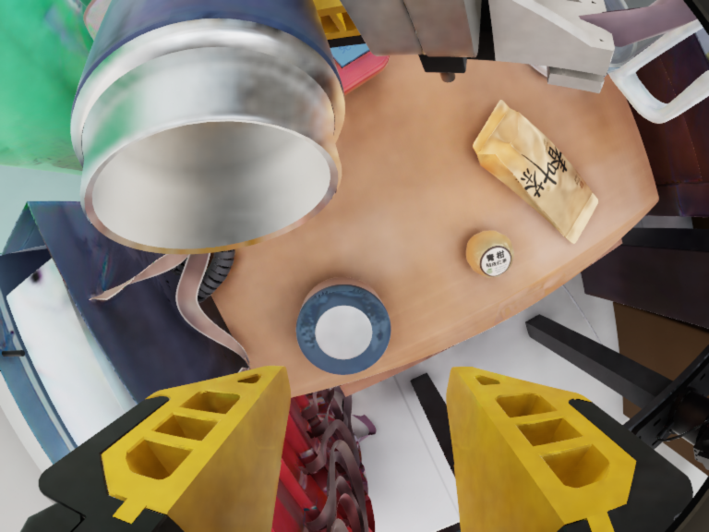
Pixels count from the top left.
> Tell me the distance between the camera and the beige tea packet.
Depth: 235 millimeters.
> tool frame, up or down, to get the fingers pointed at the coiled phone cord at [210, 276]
In the gripper frame, pointing straight at the coiled phone cord at [210, 276] requires the gripper to move down.
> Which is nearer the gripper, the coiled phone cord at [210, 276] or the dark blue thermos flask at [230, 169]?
Closer one's the dark blue thermos flask.
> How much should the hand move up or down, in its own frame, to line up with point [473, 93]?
In the tool frame, the vertical correction needed to align with point [473, 93] is 86 millimeters up.
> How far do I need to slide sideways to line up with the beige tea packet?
My estimate is 125 millimeters right.
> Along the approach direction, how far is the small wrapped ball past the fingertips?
It's 144 millimeters.
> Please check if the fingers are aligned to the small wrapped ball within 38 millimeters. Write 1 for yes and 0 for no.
0
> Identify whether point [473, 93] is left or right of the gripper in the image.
Right, I think.
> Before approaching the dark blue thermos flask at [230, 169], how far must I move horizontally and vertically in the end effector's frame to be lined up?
Move the gripper 44 millimeters left and 53 millimeters up.
